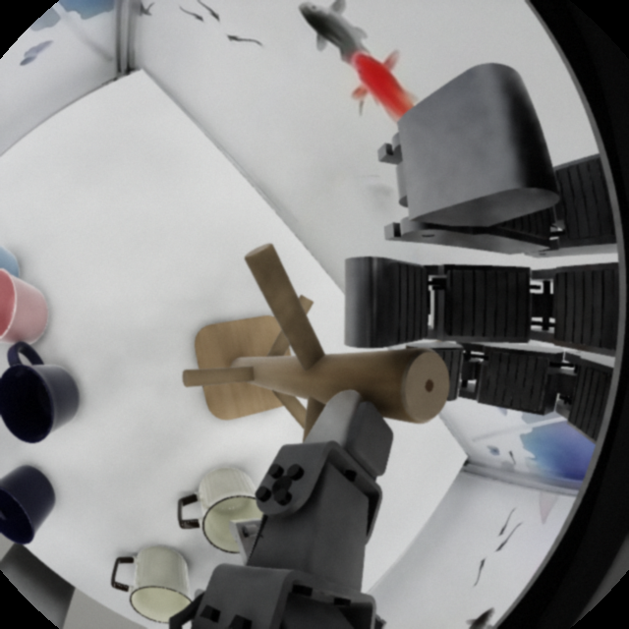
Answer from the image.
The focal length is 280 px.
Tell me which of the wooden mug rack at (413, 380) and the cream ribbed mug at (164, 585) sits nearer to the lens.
wooden mug rack

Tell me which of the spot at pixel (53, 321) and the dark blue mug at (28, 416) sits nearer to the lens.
dark blue mug at (28, 416)

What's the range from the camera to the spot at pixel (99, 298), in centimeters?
28.6

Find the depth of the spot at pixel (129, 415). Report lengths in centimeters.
28.4

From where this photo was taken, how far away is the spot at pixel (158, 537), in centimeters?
26.2

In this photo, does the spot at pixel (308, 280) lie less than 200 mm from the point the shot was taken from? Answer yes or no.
No.

